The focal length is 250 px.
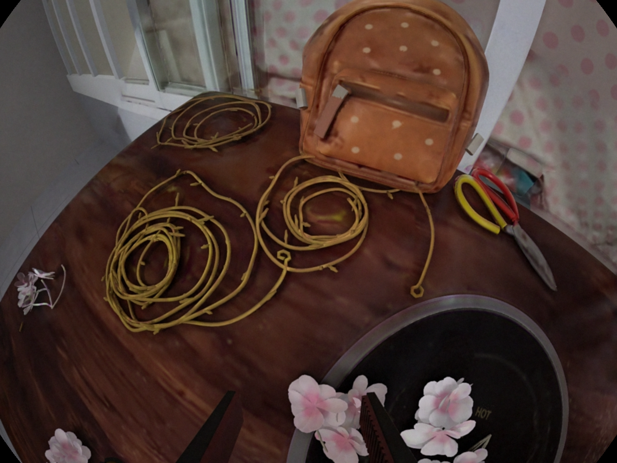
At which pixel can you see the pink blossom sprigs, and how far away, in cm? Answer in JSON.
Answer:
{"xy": [443, 395], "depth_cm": 14.8}

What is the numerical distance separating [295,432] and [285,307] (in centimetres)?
10.7

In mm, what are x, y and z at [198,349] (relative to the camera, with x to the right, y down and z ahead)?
(-94, 100, 187)

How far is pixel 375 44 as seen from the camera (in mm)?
188

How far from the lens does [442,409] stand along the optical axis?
0.141 metres

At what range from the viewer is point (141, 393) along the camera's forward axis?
0.159 meters

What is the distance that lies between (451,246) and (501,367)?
0.140 m

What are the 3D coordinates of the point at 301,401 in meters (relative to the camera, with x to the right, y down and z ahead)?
(-0.005, 0.123, 0.157)

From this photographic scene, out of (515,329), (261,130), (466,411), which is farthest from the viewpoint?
(261,130)

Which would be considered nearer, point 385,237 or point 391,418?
point 391,418

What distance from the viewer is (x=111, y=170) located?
12.24 inches

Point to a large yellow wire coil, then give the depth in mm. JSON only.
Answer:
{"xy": [145, 294], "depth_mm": 198}

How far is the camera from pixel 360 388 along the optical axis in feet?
0.522

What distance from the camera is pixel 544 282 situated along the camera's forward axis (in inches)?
8.50

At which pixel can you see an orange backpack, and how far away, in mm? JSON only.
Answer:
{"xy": [396, 83], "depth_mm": 192}

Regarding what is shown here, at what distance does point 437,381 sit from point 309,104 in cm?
30.0

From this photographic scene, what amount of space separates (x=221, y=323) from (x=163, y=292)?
6.7 cm

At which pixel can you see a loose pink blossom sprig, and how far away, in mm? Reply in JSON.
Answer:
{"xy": [30, 279], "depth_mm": 184}

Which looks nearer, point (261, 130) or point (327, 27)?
point (327, 27)

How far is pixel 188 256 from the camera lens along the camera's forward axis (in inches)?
9.25

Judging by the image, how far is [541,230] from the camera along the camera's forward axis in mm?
258
